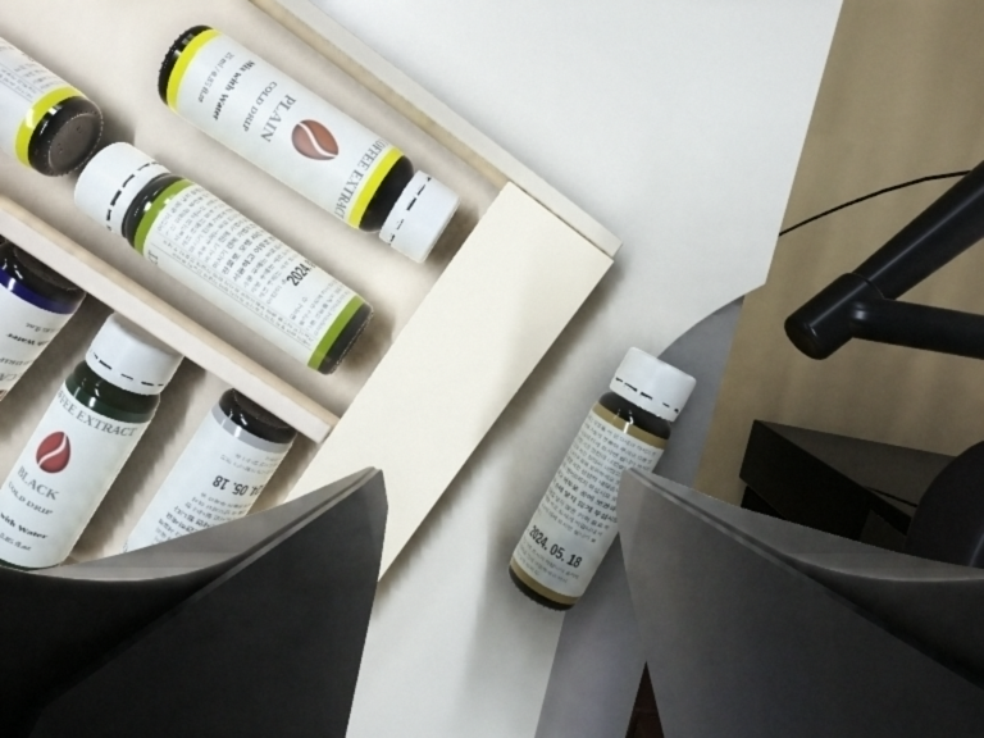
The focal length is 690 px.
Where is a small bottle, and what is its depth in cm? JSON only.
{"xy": [596, 465], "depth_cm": 19.1}
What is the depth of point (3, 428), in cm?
20.4
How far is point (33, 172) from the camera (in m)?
0.19
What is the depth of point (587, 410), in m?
0.21
